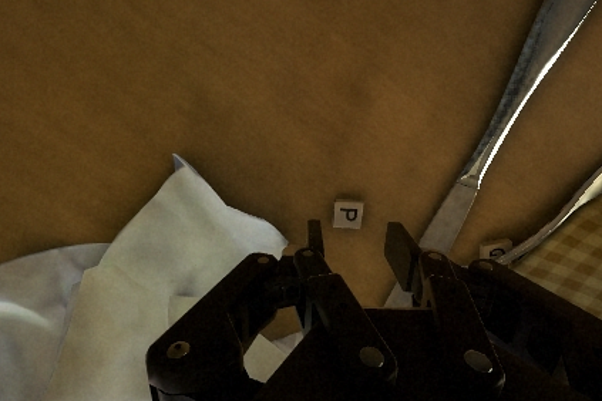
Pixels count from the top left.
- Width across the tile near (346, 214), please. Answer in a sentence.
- The breadth of the tile near (346, 214) is about 1.9 centimeters.
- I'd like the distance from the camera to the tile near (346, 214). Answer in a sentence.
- The tile near (346, 214) is at a depth of 18.9 centimeters.
